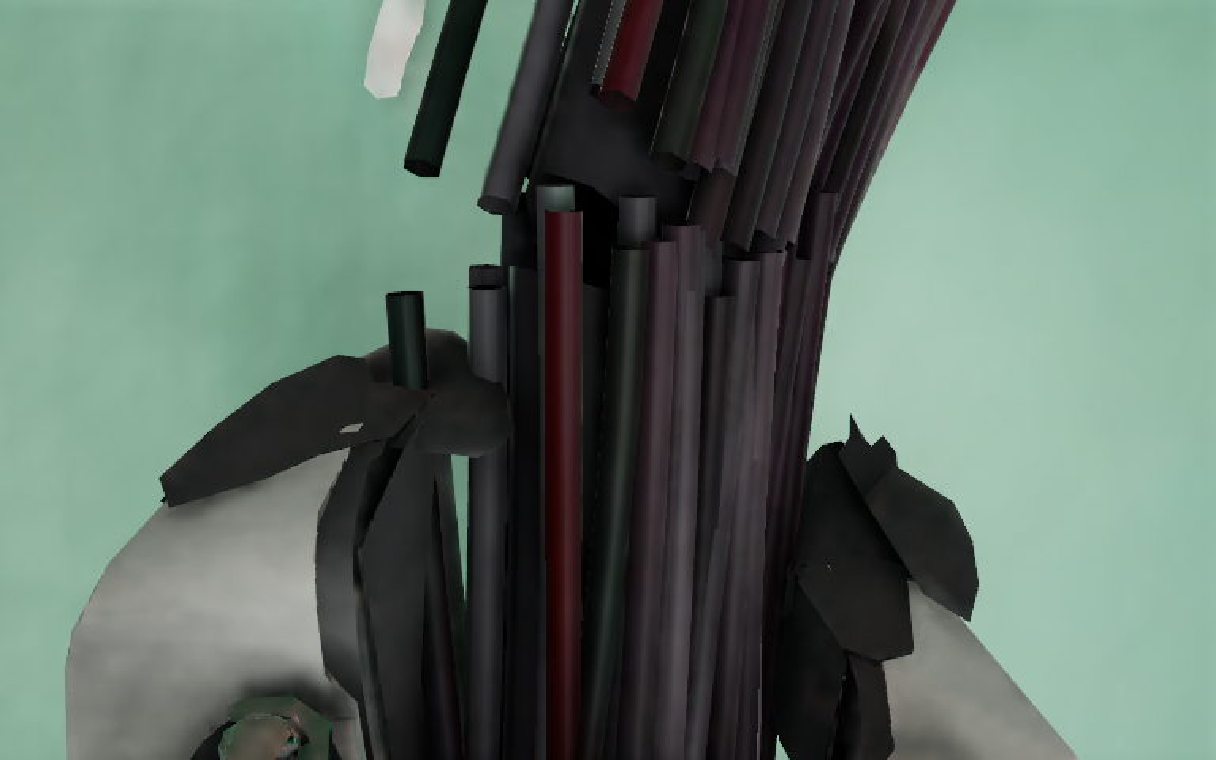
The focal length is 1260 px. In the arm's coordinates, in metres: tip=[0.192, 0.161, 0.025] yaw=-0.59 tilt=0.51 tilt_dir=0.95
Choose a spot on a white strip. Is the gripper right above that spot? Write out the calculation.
White strip: at (406, 15)
Spot straight below the gripper: (615, 402)
Gap right in the image ≈ -0.034 m
Gap up in the image ≈ 0.064 m
Image right, in the arm's axes = (cos(yaw), sin(yaw)) = (cos(-0.59), sin(-0.59)) = (0.831, -0.556)
Image up, in the arm's axes = (-sin(yaw), cos(yaw)) = (0.556, 0.831)
Move = gap right × image right + gap up × image up = -0.034 × (0.831, -0.556) + 0.064 × (0.556, 0.831) = (0.007, 0.072) m
New position = tip + move = (0.192, 0.161) + (0.007, 0.072) = (0.199, 0.233) m
Length of the move = √(0.007² + 0.072²) = 0.072 m
Lined up (within 0.02 m)? 0.072 ≥ 0.02, so no
